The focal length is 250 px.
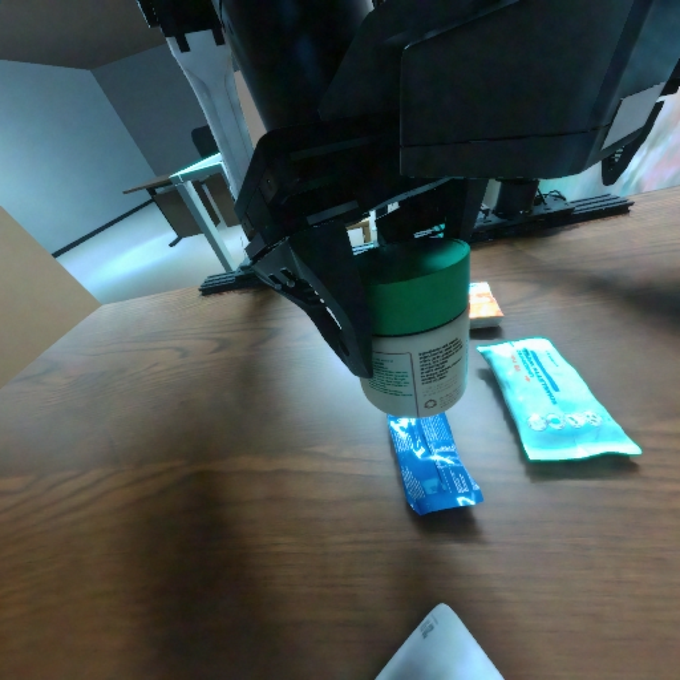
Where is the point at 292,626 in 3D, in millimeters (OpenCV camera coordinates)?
(-35, 213, 183)

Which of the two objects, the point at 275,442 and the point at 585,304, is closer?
the point at 275,442

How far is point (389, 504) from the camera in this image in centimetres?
22.4

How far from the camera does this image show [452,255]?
0.350ft

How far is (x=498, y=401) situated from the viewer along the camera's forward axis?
26.8 cm

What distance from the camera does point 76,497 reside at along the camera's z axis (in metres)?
0.29

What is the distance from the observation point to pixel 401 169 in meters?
0.07

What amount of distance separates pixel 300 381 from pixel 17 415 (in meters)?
0.51

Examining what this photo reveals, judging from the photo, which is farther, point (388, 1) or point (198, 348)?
point (198, 348)

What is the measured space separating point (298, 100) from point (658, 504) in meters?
0.35

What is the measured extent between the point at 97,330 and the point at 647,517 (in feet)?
2.99

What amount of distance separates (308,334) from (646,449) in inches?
15.38

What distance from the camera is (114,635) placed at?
0.654 feet

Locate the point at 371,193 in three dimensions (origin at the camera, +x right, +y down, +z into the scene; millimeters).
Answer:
(12, -57, 96)

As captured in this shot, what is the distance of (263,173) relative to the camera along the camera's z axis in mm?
79

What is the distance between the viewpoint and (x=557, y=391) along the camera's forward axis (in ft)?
0.78

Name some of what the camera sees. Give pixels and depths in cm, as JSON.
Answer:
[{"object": "blue packet", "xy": [417, 457], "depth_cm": 22.1}]

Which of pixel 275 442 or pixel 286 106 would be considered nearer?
pixel 286 106
